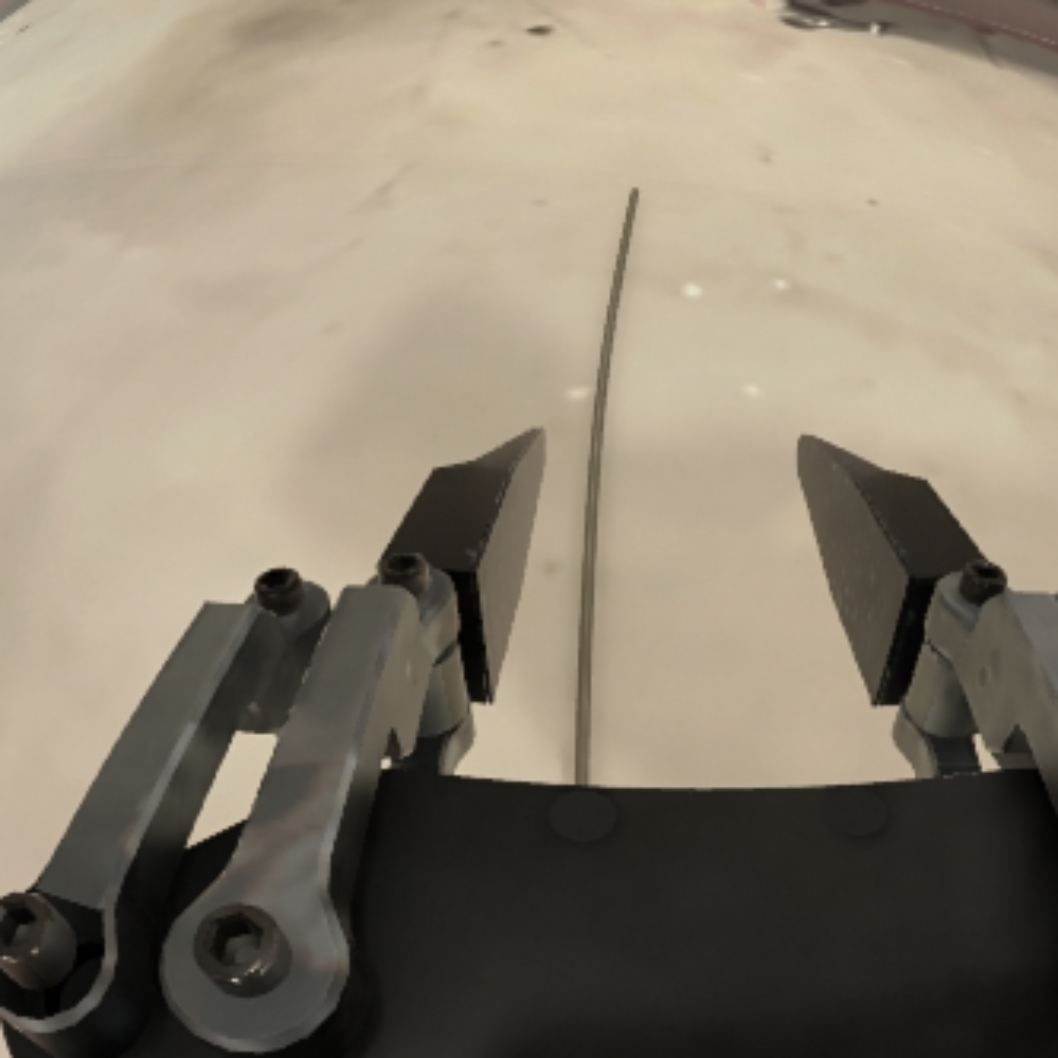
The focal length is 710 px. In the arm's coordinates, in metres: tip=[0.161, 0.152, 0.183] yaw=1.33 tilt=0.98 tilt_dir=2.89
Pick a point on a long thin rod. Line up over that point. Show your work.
Long thin rod: at (583, 745)
Going straight down, the gripper lands at: (641, 684)
Error right in the picture ≈ -0.024 m
Error up in the picture ≈ -0.029 m
Picture right, in the arm's axes = (cos(yaw), sin(yaw)) = (cos(1.33), sin(1.33)) = (0.238, 0.971)
Picture up, in the arm's axes = (-sin(yaw), cos(yaw)) = (-0.971, 0.238)
Move = error right × picture right + error up × picture up = -0.024 × (0.238, 0.971) + (-0.029) × (-0.971, 0.238) = (0.022, -0.030) m
Goal = tip + move = (0.161, 0.152) + (0.022, -0.030) = (0.183, 0.122) m
Length of the move = √(0.022² + (-0.030)²) = 0.037 m
Lined up before moving (within 0.02 m)? 0.037 ≥ 0.02, so no
